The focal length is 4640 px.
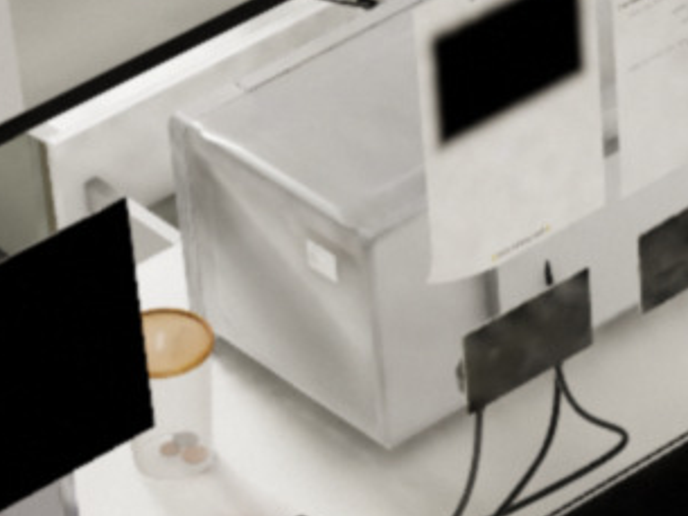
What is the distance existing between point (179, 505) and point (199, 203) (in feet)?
0.942

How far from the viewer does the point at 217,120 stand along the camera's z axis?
4251 mm

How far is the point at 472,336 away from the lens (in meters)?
3.975

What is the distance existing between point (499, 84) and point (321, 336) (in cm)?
44.2

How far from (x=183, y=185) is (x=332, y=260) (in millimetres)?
222

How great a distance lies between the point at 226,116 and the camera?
4.256 m

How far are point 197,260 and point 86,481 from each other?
0.798ft

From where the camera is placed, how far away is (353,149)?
419.1 centimetres

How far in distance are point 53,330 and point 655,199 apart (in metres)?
0.841

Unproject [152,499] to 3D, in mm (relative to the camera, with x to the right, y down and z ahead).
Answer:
(-174, 219, 4217)

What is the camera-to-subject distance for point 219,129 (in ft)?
13.901

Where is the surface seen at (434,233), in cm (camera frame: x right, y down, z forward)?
(7.6, -2.1, 388.6)

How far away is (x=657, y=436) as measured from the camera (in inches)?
166.79

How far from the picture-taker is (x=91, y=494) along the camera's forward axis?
4.229m

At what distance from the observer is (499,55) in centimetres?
384.4

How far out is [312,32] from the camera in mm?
4985

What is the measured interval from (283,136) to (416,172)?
13.9cm

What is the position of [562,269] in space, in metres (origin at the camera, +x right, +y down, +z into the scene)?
(0.200, 0.010, 4.247)
